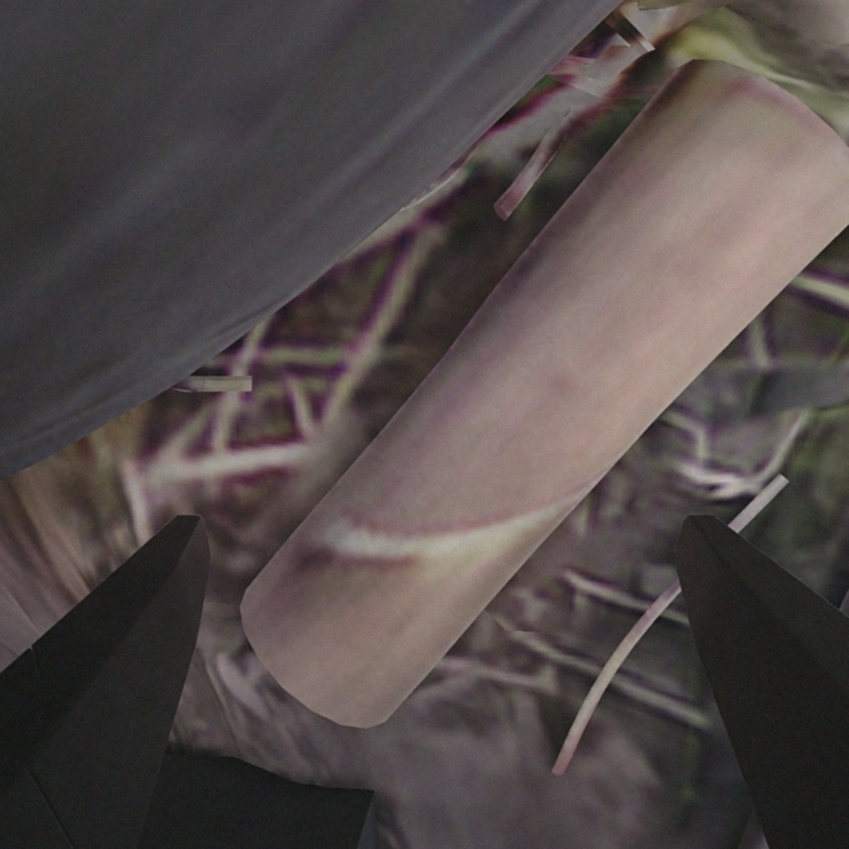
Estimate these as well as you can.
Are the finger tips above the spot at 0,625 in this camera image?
Yes.
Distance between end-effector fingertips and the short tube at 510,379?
Close to 29 millimeters.
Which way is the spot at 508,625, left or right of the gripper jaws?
Right, judging by the image.
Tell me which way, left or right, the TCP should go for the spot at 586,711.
Right, I think.
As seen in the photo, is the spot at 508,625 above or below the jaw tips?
In the photo, the spot at 508,625 is below the jaw tips.
